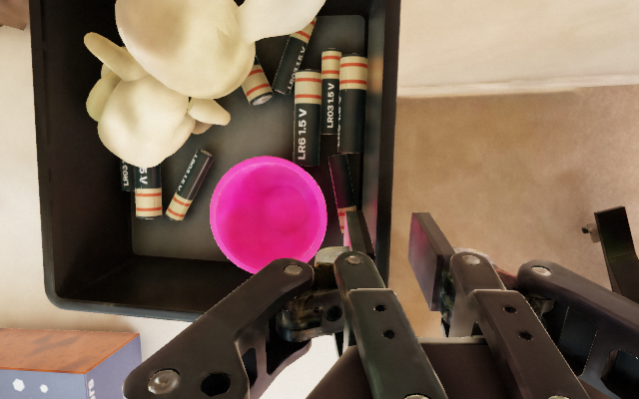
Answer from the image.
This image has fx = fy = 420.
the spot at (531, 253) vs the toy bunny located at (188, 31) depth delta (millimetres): 1083
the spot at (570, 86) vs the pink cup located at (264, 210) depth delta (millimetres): 920
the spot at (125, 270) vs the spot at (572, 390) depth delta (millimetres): 164
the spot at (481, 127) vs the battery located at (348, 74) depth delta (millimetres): 1021
